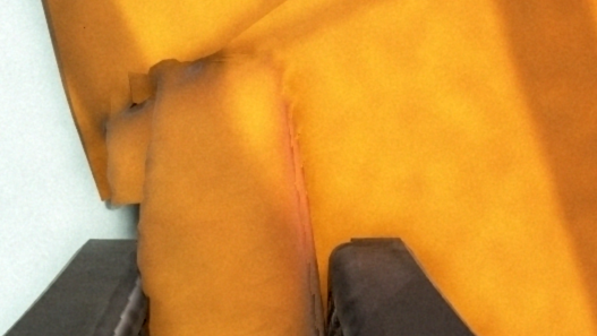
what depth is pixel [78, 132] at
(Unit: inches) I'd say 4.4 in.
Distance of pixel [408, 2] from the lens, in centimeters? The camera is 10.4 cm from pixel [408, 2].
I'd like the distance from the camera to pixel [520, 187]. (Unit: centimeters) I'd estimate 10.8 cm.
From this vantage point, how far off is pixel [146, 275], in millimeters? Close to 97 mm.
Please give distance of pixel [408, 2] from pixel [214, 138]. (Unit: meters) Around 0.019 m.
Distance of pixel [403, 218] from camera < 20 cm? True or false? true
